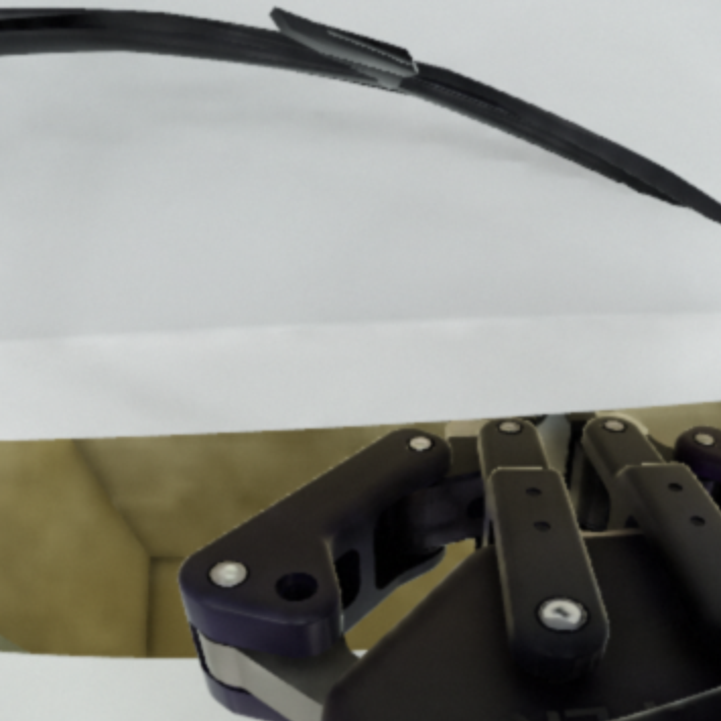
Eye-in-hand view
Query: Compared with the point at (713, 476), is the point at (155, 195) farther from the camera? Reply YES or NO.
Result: NO
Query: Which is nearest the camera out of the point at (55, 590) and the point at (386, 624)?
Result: point at (55, 590)
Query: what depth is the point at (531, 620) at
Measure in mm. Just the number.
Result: 71
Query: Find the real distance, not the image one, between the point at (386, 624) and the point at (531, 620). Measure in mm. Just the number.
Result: 333
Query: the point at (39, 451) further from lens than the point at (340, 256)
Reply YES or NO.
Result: YES
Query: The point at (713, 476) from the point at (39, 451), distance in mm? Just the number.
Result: 241
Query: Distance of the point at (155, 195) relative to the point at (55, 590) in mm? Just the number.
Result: 229
